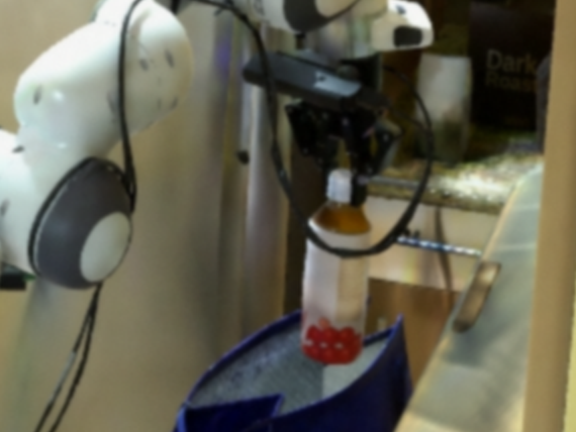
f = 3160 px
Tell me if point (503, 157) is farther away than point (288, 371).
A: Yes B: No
A
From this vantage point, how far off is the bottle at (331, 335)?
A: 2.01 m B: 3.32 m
B
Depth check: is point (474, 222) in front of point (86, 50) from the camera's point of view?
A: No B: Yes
A
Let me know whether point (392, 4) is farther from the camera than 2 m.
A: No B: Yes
B
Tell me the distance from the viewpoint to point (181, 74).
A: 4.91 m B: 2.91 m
B
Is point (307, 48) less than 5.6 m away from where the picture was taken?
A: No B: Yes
B
